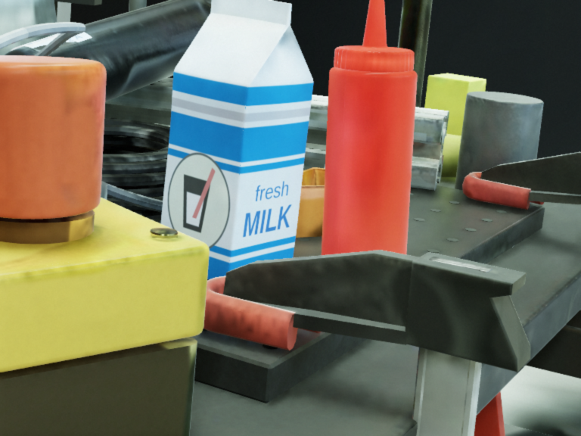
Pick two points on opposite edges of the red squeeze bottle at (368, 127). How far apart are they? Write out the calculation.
Physical size ≈ 3.4 cm
Edge pixels: (326, 126), (413, 130)
Size in the image = sqrt((413 - 326)^2 + (130 - 126)^2) = 87 px
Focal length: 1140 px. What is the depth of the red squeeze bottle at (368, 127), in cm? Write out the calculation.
Depth = focal length * physical size / size in the image = 1140 * 3.4 / 87 = 44.6 cm
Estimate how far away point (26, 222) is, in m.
0.280
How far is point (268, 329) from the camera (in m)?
0.361
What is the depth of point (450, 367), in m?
0.348
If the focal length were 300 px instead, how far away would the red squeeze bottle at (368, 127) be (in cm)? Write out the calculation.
Depth = focal length * physical size / size in the image = 300 * 3.4 / 87 = 11.7 cm
